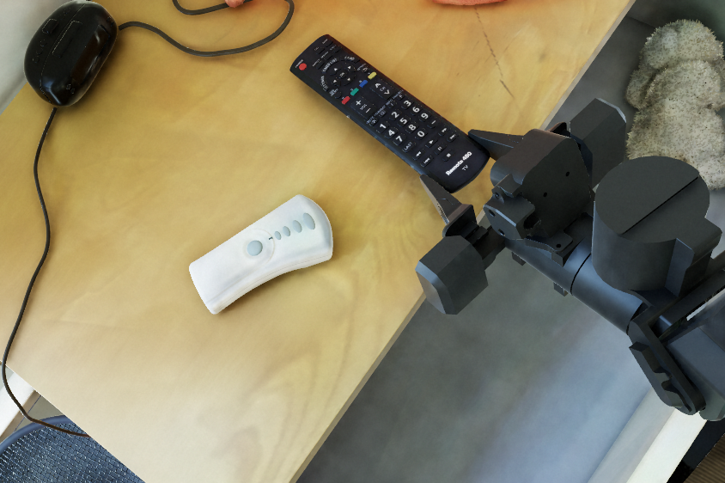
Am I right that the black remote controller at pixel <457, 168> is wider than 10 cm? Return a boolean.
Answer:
False
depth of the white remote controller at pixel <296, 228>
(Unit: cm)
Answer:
58.5 cm
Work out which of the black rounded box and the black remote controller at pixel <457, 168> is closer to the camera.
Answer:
The black remote controller
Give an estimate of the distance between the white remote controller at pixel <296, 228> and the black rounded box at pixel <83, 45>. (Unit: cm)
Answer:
29.9 cm
